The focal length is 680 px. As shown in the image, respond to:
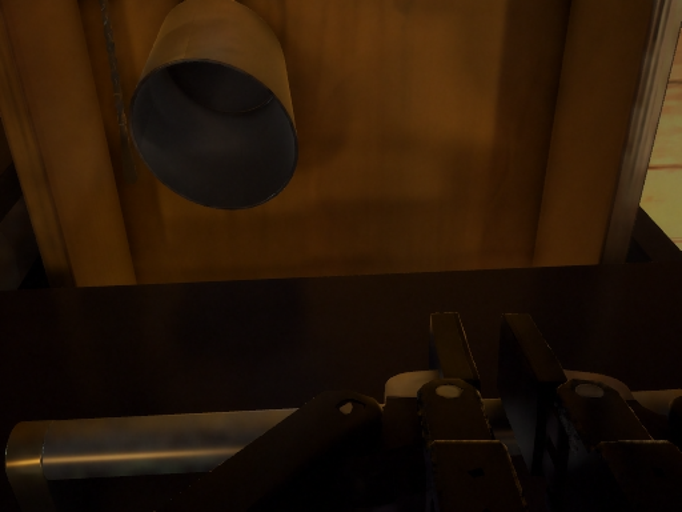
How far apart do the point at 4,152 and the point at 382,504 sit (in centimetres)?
30.7

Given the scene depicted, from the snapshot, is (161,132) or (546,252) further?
(546,252)

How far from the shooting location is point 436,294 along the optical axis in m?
0.27

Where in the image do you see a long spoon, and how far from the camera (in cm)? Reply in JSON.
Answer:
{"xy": [125, 147], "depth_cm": 36.3}

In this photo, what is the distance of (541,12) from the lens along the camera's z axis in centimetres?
34.0

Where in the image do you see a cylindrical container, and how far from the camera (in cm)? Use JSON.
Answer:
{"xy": [203, 59], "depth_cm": 26.2}

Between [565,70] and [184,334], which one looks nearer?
[184,334]

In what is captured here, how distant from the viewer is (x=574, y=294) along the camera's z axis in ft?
0.87

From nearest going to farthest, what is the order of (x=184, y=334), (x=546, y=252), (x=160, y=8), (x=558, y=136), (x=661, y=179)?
(x=184, y=334) < (x=160, y=8) < (x=558, y=136) < (x=546, y=252) < (x=661, y=179)

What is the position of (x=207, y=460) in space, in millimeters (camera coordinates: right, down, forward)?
(-32, 48, 160)

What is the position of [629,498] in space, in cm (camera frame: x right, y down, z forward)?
(3.8, 3.2, 9.0)

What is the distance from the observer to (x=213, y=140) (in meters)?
0.33

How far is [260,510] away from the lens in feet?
0.32

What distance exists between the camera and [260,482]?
0.10 metres

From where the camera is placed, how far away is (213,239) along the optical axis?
398 mm

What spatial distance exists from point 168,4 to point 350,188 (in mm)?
135

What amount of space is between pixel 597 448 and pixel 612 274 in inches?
7.46

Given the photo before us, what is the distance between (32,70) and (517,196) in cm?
26.0

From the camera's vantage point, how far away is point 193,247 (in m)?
0.40
